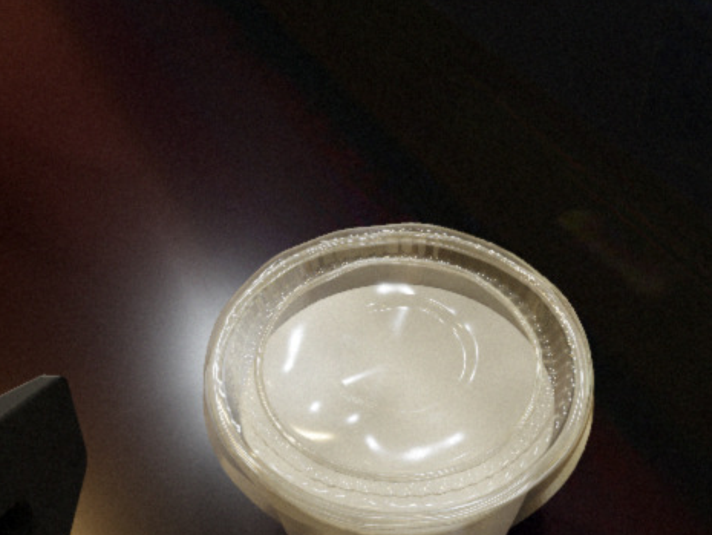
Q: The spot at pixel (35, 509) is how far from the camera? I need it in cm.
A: The depth is 9.1 cm.
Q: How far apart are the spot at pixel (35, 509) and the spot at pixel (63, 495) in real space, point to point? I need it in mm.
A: Just about 7 mm.
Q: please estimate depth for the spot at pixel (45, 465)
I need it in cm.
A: Estimated at 9.3 cm.
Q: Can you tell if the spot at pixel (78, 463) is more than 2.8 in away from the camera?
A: Yes.
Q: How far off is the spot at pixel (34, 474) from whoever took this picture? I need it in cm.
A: I'd say 9.0 cm.
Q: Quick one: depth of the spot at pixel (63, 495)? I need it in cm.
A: Maybe 9.8 cm.
